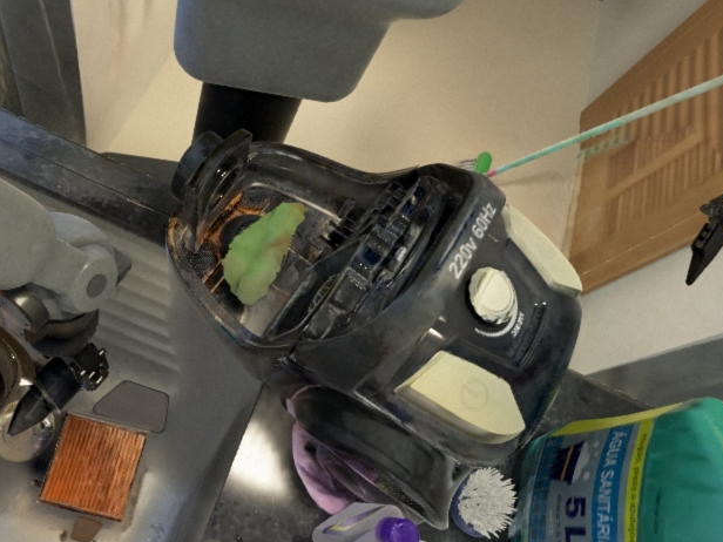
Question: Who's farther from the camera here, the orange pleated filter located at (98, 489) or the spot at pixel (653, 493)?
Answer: the orange pleated filter located at (98, 489)

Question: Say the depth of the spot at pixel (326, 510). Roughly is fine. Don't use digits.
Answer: sixty-two centimetres

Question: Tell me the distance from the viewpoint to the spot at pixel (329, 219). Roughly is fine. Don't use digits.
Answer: seventy-three centimetres

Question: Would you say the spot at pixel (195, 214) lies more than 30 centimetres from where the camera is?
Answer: yes

